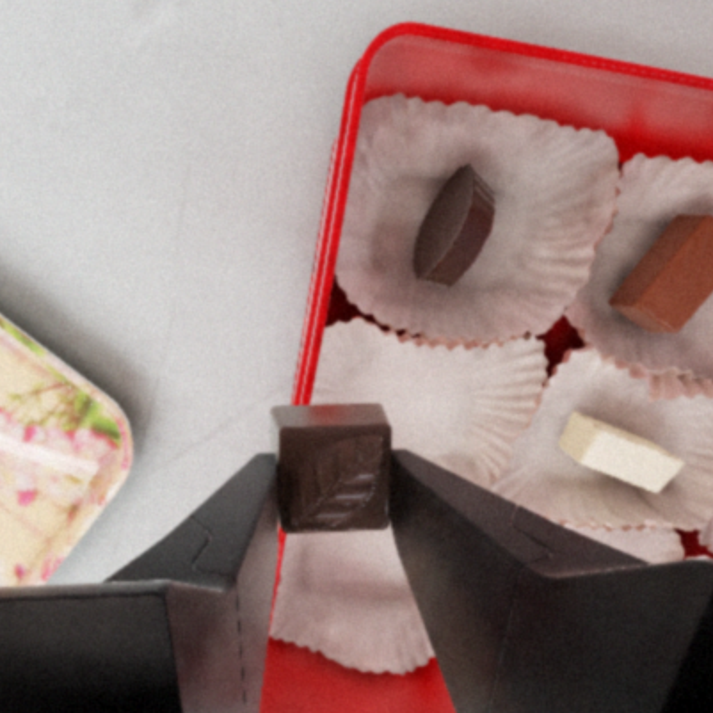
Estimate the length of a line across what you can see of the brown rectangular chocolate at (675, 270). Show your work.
Real size ~ 2.4 cm
Edge pixels: (649, 249), (708, 296)
Size in pixels = sqrt((708 - 649)**2 + (296 - 249)**2) = 75 px
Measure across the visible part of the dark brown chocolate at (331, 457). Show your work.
Real size ~ 2.7 cm
Edge pixels: (331, 404), (331, 531)
Size in pixels = 531 - 404 = 127 px
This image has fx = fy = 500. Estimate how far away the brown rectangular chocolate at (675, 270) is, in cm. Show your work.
Distance = focal length * real size / size in pixels = 500 * 2.4 / 75 = 16.0 cm
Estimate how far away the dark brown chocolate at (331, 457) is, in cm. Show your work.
Distance = focal length * real size / size in pixels = 500 * 2.7 / 127 = 10.6 cm
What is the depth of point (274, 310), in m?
0.188
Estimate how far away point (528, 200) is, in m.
0.175
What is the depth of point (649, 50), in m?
0.165
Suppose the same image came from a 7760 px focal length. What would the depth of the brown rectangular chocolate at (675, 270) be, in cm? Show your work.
Distance = focal length * real size / size in pixels = 7760 * 2.4 / 75 = 248.3 cm
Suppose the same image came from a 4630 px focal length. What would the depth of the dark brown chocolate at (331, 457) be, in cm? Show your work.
Distance = focal length * real size / size in pixels = 4630 * 2.7 / 127 = 98.4 cm
